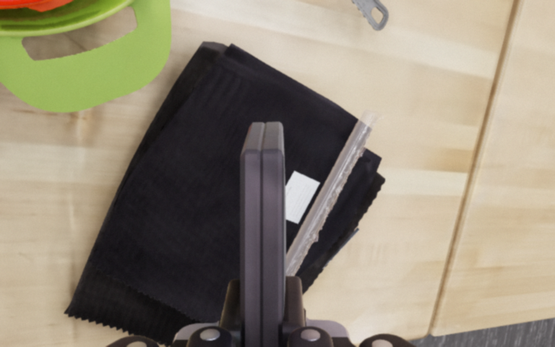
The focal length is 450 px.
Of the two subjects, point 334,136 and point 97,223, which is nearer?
point 97,223

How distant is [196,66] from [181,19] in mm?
40

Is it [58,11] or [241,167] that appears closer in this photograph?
[241,167]

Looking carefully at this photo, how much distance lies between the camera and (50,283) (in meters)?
0.33

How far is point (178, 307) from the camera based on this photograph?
0.35m

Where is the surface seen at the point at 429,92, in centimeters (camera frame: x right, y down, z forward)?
(15.2, -8.1, 44.8)

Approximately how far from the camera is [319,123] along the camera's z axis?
14.04 inches

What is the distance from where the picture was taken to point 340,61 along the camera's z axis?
15.48 inches

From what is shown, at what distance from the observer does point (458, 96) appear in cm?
46.7

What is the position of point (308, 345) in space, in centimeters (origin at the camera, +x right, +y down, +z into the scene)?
(0.8, 4.4, 11.6)

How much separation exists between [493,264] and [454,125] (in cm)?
21.4

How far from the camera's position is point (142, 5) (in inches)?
9.18

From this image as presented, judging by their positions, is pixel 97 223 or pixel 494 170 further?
pixel 494 170

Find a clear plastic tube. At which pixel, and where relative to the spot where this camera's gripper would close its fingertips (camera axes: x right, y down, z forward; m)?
(303, 237), offset (0.026, 0.004, 0.196)

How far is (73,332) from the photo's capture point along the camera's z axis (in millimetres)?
350

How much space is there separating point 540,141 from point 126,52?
20.24 inches

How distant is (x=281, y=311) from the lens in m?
0.13

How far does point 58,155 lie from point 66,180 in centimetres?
1.9
